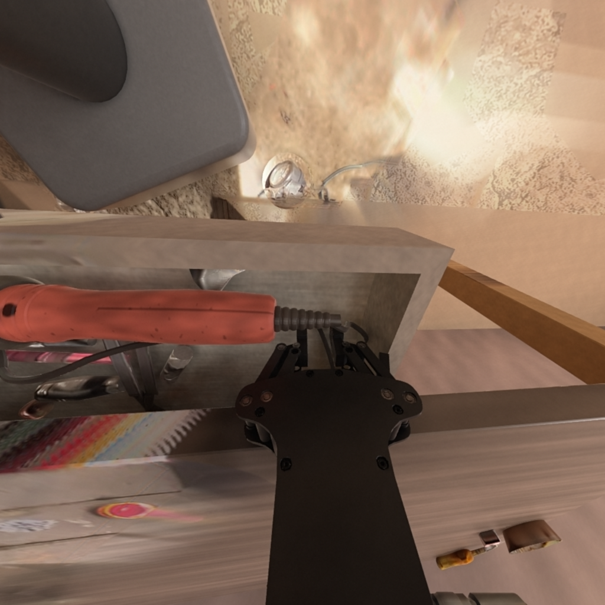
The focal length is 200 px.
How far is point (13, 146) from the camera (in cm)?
40.7
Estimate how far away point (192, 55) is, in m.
0.37
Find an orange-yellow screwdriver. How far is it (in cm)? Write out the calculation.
Pixel: (458, 555)
Endpoints: (436, 563), (492, 549)
Size in the image = sqrt((492 - 436)**2 + (563 - 549)**2) = 58 px
Real size ~ 10.8 cm
Distance = focal length * real size / size in the image = 200 * 10.8 / 58 = 37.2 cm
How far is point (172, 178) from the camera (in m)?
0.47
